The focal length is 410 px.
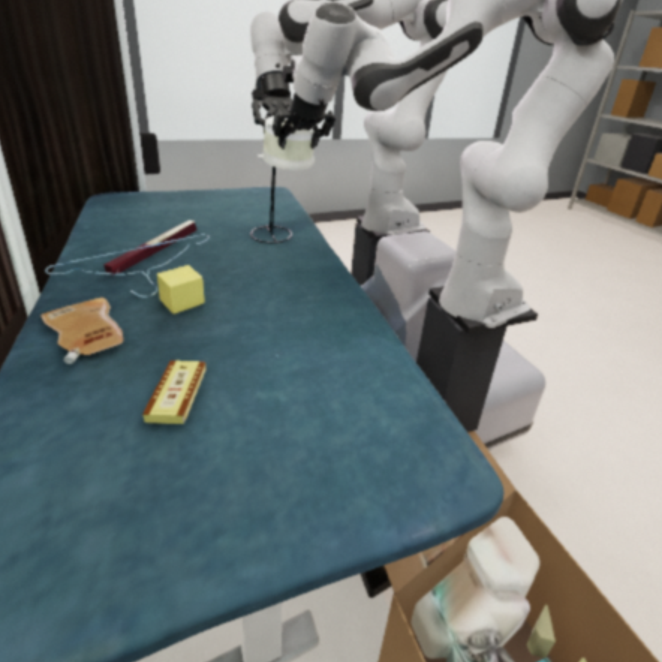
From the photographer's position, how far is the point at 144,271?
1062 millimetres

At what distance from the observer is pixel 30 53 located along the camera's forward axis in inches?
46.10

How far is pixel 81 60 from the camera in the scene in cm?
121.8

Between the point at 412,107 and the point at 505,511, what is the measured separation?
111.1cm

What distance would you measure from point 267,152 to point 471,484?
2.633ft

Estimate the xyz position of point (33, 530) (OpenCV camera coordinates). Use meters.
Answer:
(-0.350, 0.216, 0.585)

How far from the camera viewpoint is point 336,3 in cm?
61.2

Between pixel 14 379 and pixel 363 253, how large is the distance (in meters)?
0.964

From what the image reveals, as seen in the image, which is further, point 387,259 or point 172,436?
point 387,259

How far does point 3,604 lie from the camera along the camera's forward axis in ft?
1.739

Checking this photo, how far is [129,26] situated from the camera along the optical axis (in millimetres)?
1995

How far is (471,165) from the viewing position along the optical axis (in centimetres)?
80.1

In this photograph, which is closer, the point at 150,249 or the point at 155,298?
the point at 155,298

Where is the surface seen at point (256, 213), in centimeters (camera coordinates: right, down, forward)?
(-25.6, -44.8, 141.3)

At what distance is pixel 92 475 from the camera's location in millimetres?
641

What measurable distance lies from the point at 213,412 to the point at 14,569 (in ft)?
0.893

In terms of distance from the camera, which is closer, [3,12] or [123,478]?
[123,478]
